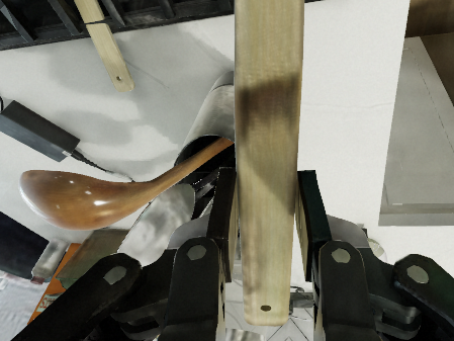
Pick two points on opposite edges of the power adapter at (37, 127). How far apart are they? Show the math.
Actual size ≈ 5.4 cm
Opposite edges: (28, 145), (43, 117)
Apparent size = √((43 - 28)² + (145 - 117)²) = 32 px
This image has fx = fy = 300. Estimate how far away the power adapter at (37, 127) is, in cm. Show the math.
Distance = focal length × actual size / apparent size = 300 × 5.4 / 32 = 50.6 cm
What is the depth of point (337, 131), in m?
0.446
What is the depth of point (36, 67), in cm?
40.9
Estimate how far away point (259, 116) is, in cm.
10.2
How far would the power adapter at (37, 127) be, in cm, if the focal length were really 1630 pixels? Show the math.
Distance = focal length × actual size / apparent size = 1630 × 5.4 / 32 = 275.1 cm
